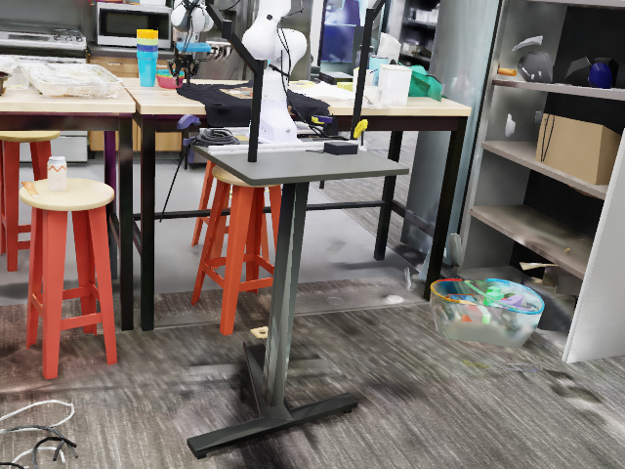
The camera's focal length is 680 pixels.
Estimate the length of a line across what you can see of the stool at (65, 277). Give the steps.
Actual span ≈ 33.5 cm
Opposite edges: (28, 279), (111, 275)
Span in pixels = √((111 − 28)² + (279 − 275)²) = 83 px
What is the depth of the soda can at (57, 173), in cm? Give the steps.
Actual span ≈ 12.6 cm
Opposite edges: (57, 156), (57, 191)
Span in pixels = 191 − 156 = 35 px
Depth = focal length × actual span / span in pixels = 680 × 12.6 / 35 = 244.8 cm
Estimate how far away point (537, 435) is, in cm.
255.4
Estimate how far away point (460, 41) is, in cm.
362.9
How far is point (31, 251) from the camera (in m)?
2.573
